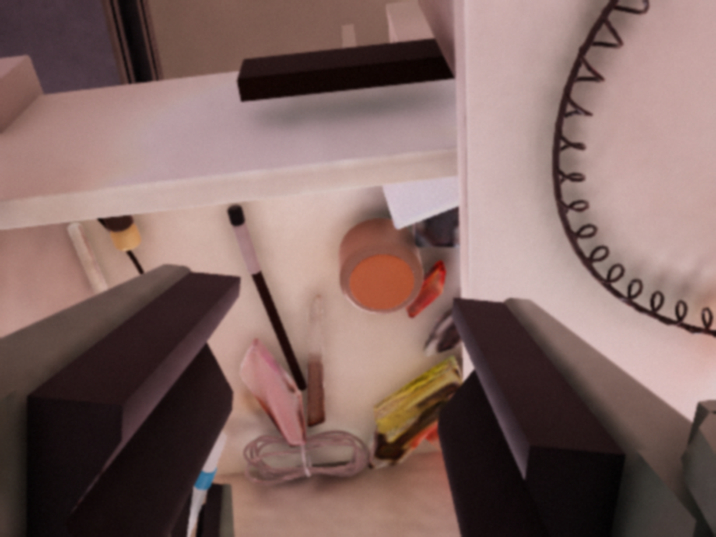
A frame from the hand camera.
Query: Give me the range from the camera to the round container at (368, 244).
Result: 331 mm
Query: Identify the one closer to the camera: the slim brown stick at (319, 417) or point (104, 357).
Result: point (104, 357)
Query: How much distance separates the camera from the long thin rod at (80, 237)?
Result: 345 mm
